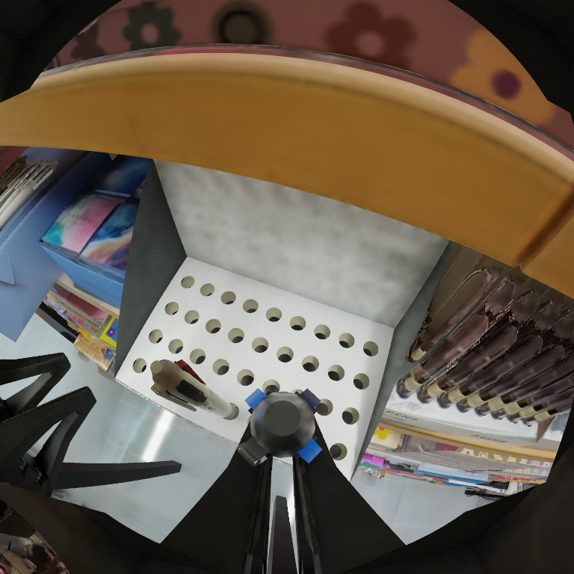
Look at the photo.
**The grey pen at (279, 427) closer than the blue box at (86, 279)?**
Yes.

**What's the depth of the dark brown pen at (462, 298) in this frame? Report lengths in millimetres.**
134 mm.

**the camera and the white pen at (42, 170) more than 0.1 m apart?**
Yes.

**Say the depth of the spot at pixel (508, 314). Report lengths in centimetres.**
13.3 cm.

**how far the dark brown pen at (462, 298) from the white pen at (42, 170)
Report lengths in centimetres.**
37.4 cm.

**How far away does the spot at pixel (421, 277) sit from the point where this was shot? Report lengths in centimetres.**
16.7 cm.

